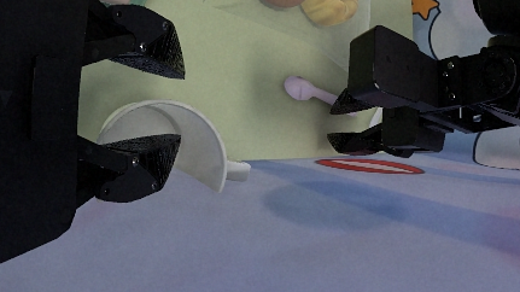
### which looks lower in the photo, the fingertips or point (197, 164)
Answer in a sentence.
In the photo, point (197, 164) appears lower than the fingertips.

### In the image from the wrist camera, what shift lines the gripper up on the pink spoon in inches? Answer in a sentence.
Move the gripper 3 inches right and 1 inch up.

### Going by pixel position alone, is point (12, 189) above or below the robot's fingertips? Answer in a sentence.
In the image, point (12, 189) is below the robot's fingertips.

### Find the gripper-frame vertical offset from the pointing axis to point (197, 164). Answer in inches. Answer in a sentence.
In the tool frame, the vertical correction needed to align with point (197, 164) is 2 inches down.

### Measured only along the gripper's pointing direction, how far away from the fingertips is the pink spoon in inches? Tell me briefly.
Roughly 7 inches.

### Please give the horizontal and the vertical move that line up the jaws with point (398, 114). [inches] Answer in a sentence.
Jog 7 inches right and 0 inches down.

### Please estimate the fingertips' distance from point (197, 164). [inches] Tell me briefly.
About 3 inches.

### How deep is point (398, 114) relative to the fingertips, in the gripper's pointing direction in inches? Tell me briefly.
Roughly 3 inches.

